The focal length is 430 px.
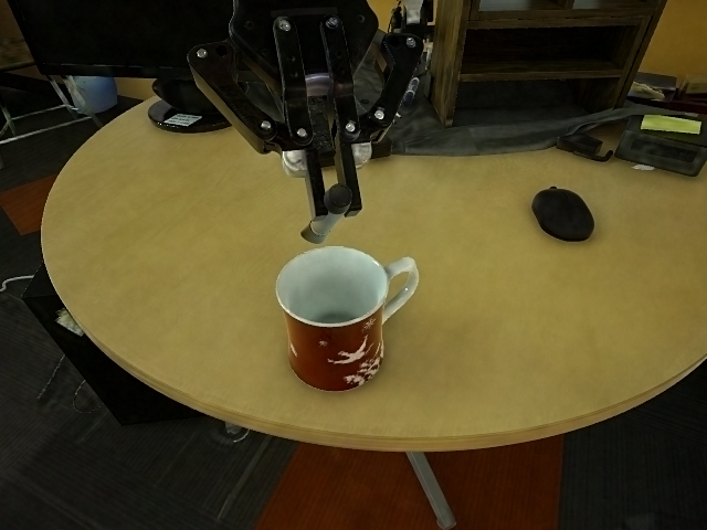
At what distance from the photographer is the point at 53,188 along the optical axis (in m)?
0.632

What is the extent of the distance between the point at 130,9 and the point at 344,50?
0.669 metres

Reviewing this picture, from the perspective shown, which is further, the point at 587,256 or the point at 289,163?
the point at 587,256

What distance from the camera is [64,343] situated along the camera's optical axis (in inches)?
34.63

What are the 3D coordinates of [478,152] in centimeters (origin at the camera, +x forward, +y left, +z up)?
(69.3, -20.4, 18.2)

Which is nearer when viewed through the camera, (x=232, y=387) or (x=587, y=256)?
(x=232, y=387)

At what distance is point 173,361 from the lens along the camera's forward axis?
40.2cm

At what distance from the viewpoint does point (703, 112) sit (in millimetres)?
1257

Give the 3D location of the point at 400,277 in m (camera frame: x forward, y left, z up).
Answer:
(0.485, -0.053, -0.014)

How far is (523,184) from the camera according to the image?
0.629m

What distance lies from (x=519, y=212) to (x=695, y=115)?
1358mm

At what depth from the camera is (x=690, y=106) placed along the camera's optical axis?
1.257 m

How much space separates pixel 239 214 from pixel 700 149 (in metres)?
0.663

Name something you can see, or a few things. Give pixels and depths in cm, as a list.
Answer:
- black mouse [549,210]: 54.0 cm
- red mug [351,300]: 41.5 cm
- marker [340,202]: 21.9 cm

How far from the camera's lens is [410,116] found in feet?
2.660

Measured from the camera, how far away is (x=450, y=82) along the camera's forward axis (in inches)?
28.48

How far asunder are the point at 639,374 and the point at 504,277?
0.512ft
